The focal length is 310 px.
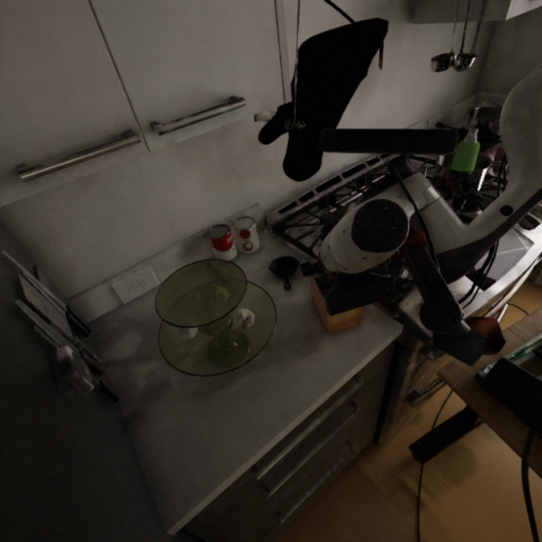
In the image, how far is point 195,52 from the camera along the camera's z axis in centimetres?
51.0

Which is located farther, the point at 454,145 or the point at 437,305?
the point at 454,145

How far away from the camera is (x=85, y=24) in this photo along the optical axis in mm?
416

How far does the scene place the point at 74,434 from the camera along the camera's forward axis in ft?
1.441

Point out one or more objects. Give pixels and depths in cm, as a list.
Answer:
- counter drawer [341,423]: 86.5 cm
- green glass cake stand [187,296]: 69.6 cm
- red label can [221,233]: 102.3 cm

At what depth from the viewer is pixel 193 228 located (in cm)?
104.3

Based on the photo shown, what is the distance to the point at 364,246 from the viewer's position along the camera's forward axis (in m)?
0.401

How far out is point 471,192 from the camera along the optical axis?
1.080 metres

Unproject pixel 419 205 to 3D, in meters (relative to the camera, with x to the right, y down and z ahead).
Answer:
(0.203, -0.090, 0.427)

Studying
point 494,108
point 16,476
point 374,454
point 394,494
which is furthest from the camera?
point 494,108

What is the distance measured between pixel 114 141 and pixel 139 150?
0.061 meters

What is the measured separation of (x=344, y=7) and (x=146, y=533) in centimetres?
139.7

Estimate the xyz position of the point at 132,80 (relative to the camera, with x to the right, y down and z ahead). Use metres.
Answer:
(-0.211, -0.291, 0.477)

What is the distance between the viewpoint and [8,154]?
0.433m

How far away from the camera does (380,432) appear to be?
4.289 ft

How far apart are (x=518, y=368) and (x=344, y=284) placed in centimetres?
29.3

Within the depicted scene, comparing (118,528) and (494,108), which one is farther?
(494,108)

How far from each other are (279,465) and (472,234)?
699 millimetres
